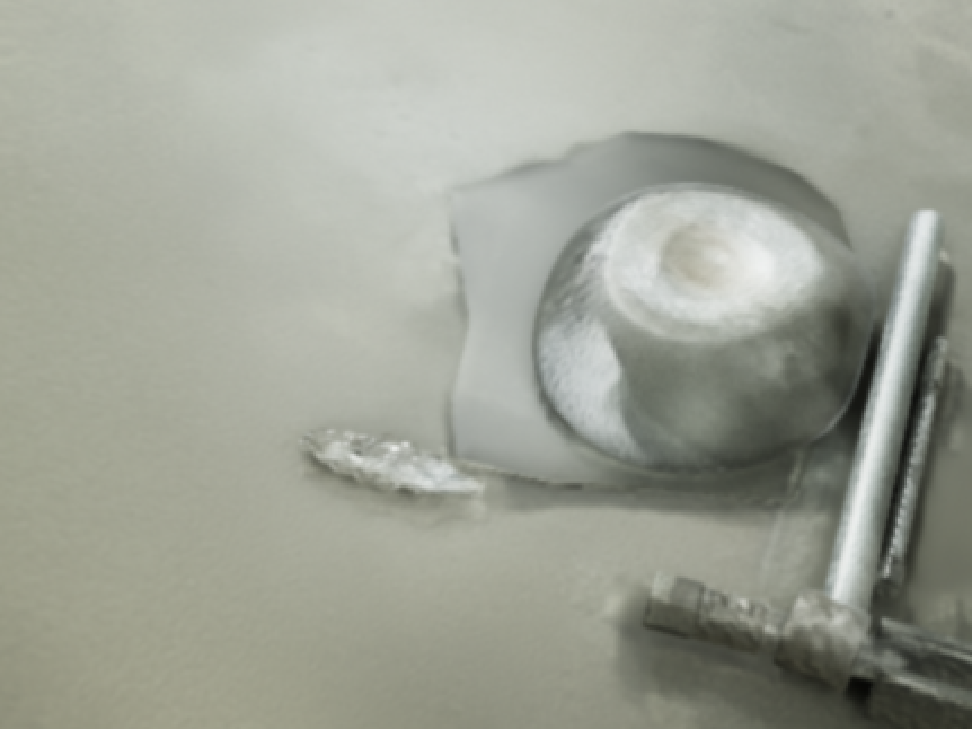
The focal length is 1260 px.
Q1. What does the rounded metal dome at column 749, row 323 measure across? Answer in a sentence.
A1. The width across the rounded metal dome at column 749, row 323 works out to 18.9 cm.

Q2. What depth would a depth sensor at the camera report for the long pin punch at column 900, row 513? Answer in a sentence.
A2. The picture puts the long pin punch at column 900, row 513 at a depth of 66.0 cm.

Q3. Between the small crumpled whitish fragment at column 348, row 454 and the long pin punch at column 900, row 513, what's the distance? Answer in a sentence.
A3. The distance separating the small crumpled whitish fragment at column 348, row 454 and the long pin punch at column 900, row 513 is roughly 29.0 cm.

